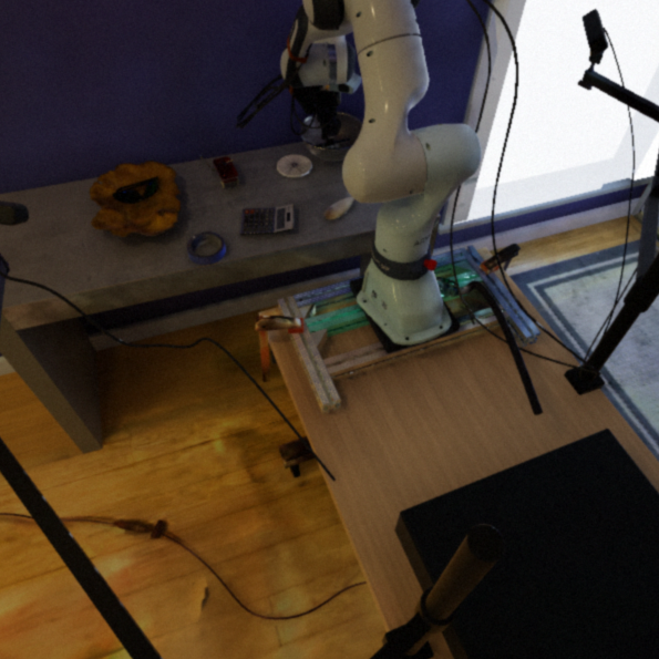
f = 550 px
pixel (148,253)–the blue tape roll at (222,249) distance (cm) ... 19
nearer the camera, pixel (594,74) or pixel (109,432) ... pixel (594,74)
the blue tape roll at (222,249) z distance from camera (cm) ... 140
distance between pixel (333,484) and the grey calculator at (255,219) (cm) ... 77
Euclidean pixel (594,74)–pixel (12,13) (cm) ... 133
